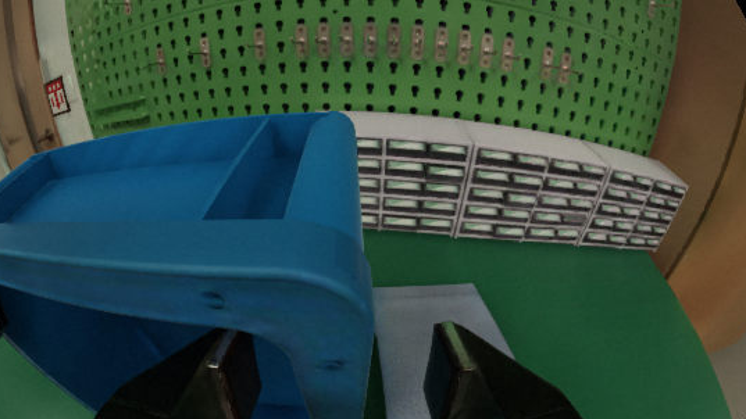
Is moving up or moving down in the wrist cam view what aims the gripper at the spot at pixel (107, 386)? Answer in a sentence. To face the spot at pixel (107, 386) head-on, the arm should shift in its camera frame down.
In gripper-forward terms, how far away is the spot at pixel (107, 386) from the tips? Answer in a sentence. The along-axis distance from the fingertips to the spot at pixel (107, 386) works out to 6.7 cm.
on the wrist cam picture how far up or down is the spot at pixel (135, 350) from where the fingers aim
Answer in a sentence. The up/down move of the end effector in its own frame that lines it up with the spot at pixel (135, 350) is 11.8 cm down.
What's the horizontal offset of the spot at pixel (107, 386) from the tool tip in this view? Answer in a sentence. Taken left-right from the claw, the spot at pixel (107, 386) is located 20.9 cm to the left.
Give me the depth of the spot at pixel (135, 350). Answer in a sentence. The z-distance from the camera to the spot at pixel (135, 350) is 23.2 cm.
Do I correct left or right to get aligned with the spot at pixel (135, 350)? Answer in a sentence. Relative to the gripper, the spot at pixel (135, 350) is on the left.
